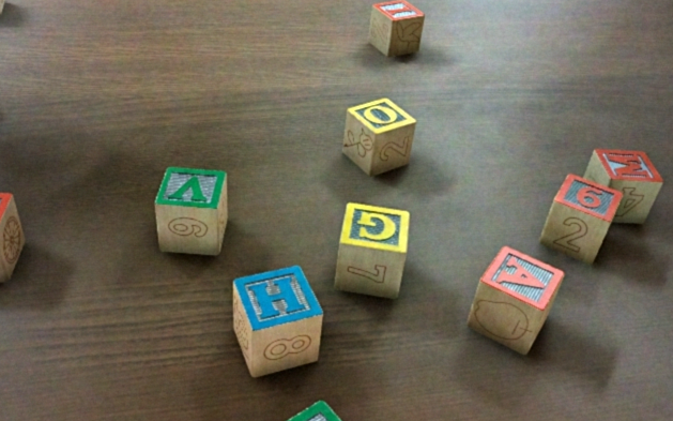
From where this photo was taken, how far away is the wooden block at (365,261)?
=> 0.308m.
pixel (124,265) or pixel (415,399) nearer to camera
=> Pixel (415,399).
Compute the depth of pixel (150,137) in camera coordinates.
=> 0.406m.
Need depth of pixel (672,60) from the camera.
=> 0.552m.
Along the viewing direction, how far away is pixel (611,367)?
=> 0.300m.
Which is at a greater distance from the camera, pixel (643,88) or pixel (517,155)?
=> Pixel (643,88).
